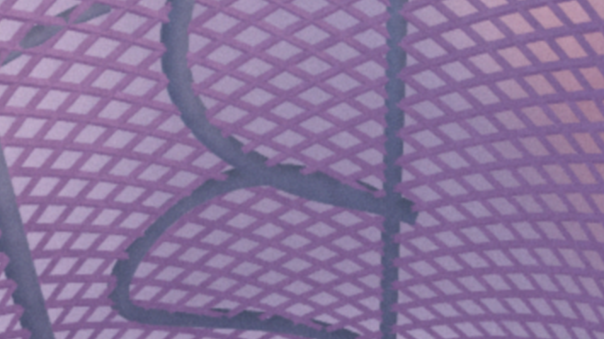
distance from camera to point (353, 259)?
about 165 mm

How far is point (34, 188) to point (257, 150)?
about 26 mm

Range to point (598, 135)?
about 133 mm

